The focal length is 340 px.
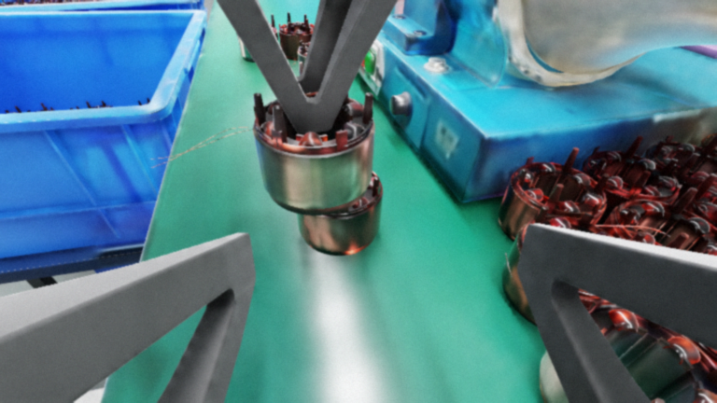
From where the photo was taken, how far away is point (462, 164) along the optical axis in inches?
8.40

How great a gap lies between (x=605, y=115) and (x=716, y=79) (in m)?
0.133

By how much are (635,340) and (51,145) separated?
43.5 cm

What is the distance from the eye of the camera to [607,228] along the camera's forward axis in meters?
0.175

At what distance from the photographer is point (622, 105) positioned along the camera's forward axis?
22.1 centimetres

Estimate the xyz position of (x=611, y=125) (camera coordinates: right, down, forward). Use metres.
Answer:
(0.156, -0.047, 0.211)

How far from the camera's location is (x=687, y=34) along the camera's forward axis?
16.8cm

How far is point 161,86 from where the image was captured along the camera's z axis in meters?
0.348

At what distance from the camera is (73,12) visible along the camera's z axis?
0.524 meters

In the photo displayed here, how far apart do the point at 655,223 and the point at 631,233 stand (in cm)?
2.8

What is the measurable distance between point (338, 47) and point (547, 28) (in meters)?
0.154

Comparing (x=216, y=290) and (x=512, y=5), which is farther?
(x=512, y=5)

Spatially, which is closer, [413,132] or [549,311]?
[549,311]

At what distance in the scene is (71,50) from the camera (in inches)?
21.53

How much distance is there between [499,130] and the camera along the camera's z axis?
0.194m

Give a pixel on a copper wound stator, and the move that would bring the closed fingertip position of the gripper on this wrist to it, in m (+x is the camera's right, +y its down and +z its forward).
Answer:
(300, 175), offset (-0.028, -0.022, 0.040)

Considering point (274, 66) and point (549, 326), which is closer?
point (549, 326)

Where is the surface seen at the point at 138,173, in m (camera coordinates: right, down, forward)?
(-0.230, -0.030, 0.358)
